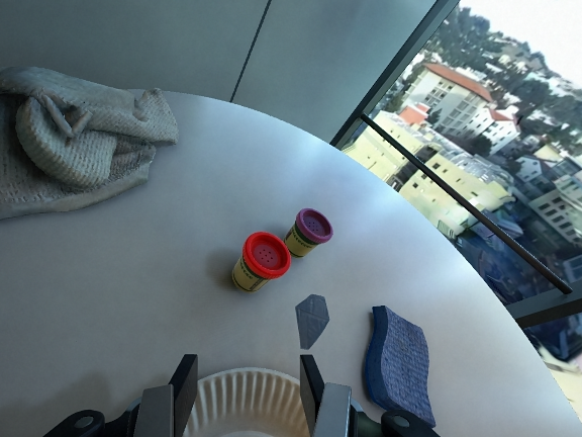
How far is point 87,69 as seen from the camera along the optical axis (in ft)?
1.66

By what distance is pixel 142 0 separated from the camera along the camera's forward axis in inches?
19.32

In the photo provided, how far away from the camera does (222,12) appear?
626mm

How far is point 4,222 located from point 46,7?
0.48 m

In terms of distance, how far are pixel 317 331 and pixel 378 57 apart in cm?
144.5

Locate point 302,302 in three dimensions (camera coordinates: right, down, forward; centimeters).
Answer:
(1.0, 10.1, 30.3)

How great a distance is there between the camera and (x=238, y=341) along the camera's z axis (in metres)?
0.23

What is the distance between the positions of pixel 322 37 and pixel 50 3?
82.0 cm

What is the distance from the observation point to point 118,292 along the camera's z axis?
0.20m

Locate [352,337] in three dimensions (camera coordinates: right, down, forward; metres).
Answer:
(0.069, 0.142, 0.311)

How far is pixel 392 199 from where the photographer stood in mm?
648

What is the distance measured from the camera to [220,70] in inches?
29.47

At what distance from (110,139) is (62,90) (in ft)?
0.20

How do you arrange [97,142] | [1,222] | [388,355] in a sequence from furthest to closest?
[388,355], [97,142], [1,222]

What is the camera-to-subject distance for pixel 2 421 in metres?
0.13

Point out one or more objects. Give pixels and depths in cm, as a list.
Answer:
- blue kitchen sponge [388,368]: 28.4 cm
- container [255,280]: 25.0 cm

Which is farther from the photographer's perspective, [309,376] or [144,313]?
[144,313]

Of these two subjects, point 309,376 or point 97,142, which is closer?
point 309,376
